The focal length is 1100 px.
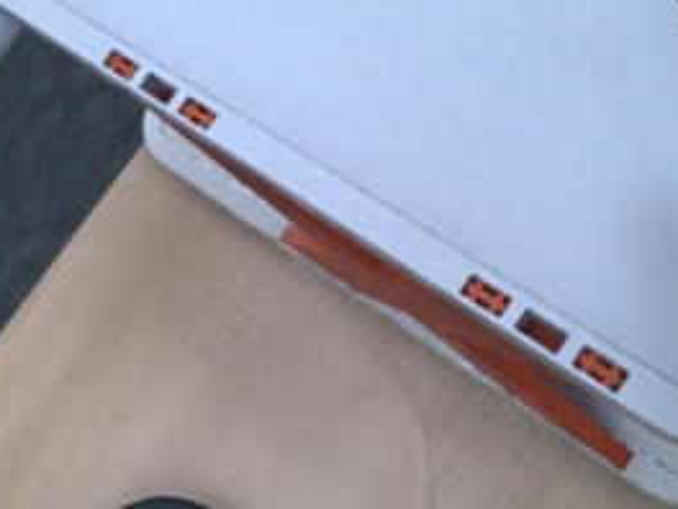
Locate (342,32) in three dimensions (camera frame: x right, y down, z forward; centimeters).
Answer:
(0.1, -5.3, 25.9)

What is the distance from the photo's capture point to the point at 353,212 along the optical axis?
0.245 m

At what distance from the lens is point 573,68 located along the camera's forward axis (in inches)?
9.58

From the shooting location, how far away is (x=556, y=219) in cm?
23.6

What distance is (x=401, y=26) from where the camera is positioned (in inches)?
10.06

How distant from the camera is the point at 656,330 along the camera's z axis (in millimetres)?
226

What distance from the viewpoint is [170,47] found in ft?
0.884

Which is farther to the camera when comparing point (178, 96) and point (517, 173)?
point (178, 96)

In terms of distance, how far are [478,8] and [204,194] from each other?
0.696 ft

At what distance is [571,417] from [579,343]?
0.433 feet

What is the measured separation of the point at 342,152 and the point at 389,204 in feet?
0.055

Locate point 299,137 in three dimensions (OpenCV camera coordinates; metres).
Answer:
(-0.009, -0.027, 0.255)

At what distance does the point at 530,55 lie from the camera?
0.809 feet

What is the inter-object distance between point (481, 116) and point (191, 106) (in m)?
0.069

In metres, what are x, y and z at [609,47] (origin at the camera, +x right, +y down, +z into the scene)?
(0.058, -0.045, 0.243)

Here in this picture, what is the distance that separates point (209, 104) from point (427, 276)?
0.068 m

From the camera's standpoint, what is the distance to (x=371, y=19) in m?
0.258

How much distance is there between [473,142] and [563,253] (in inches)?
1.22

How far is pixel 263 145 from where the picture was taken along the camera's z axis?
0.834 feet
